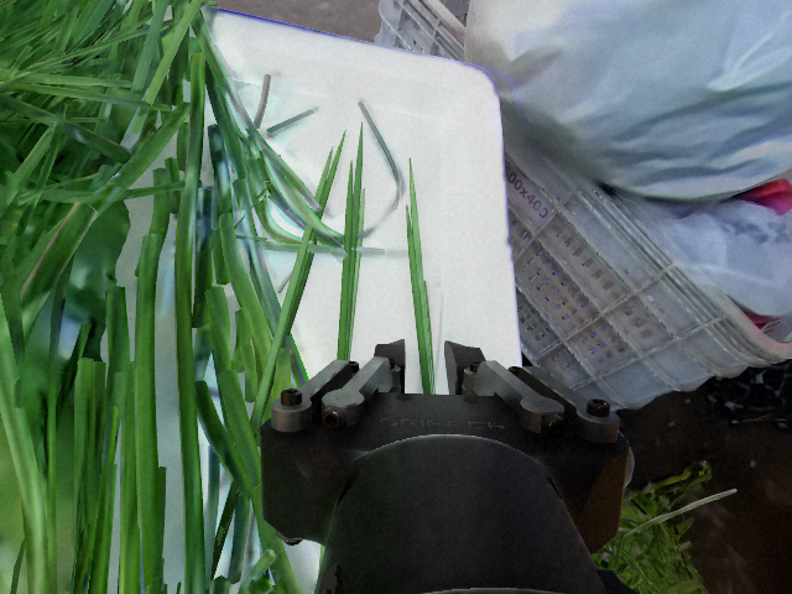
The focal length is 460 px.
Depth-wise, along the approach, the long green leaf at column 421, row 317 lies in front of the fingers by 14 millimeters.
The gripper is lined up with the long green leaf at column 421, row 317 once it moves 1 millimeter to the left and 11 millimeters up.
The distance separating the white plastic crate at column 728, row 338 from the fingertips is 346 millimeters.
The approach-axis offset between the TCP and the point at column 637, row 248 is 234 millimeters.
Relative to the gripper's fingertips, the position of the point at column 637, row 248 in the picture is higher.
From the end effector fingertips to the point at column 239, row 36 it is 221 millimeters.
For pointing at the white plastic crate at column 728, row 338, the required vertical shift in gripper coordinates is down.
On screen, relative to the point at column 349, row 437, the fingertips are higher.
